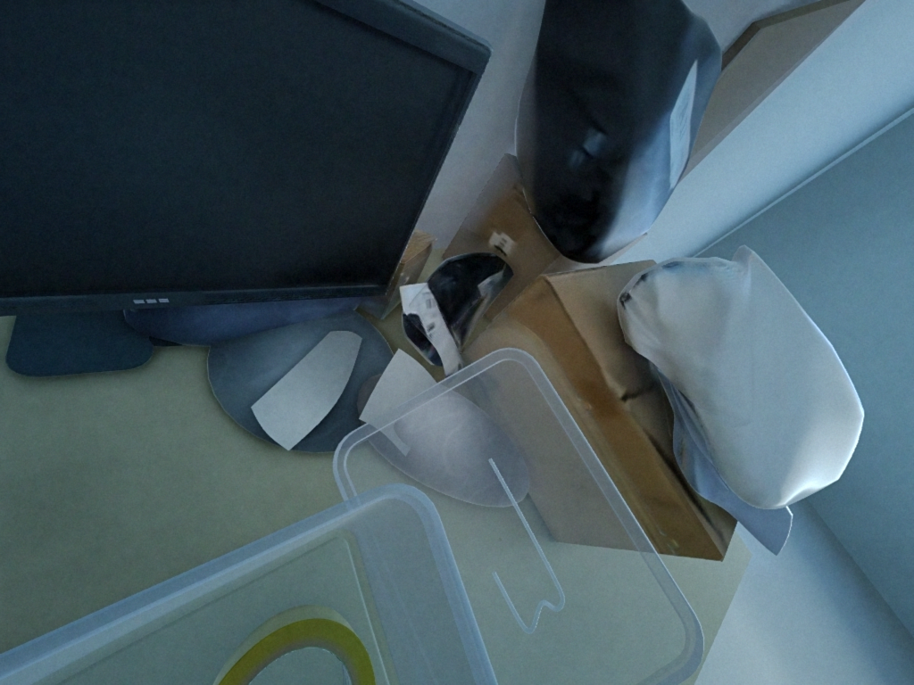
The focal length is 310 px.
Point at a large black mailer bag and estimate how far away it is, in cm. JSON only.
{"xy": [619, 168], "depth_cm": 31.3}
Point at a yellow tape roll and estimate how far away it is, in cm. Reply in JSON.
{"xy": [268, 645], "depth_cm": 22.0}
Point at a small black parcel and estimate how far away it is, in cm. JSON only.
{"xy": [443, 310], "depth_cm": 40.7}
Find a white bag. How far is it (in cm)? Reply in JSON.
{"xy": [725, 375], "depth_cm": 23.9}
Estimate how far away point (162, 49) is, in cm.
14.6
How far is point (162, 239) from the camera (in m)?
0.229
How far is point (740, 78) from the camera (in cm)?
55.3
